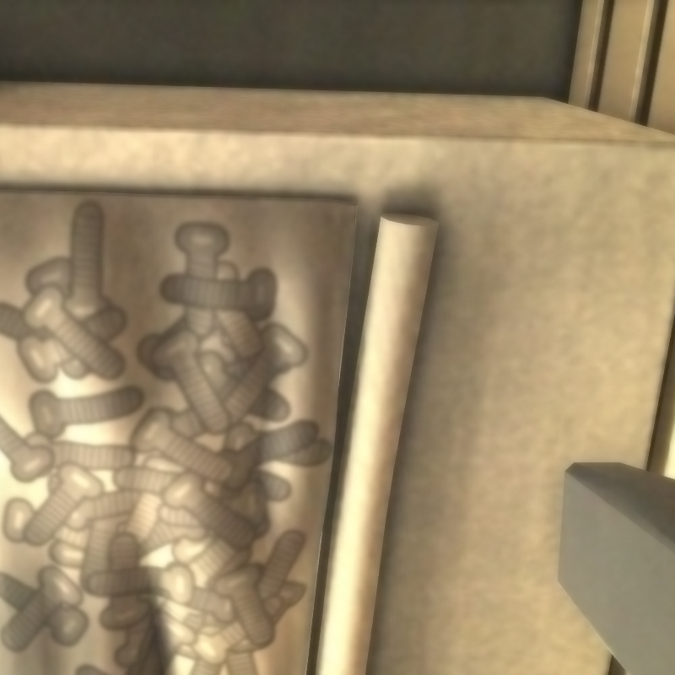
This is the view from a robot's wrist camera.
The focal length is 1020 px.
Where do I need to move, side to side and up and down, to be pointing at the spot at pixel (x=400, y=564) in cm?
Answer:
3.1 cm to the right; 2.3 cm down.
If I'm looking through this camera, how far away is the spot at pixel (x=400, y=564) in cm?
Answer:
Approx. 16.2 cm.
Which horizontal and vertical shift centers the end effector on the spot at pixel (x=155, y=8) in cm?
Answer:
0.9 cm to the left; 6.9 cm up.
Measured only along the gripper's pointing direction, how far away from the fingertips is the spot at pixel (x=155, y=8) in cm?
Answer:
Approx. 10.0 cm.
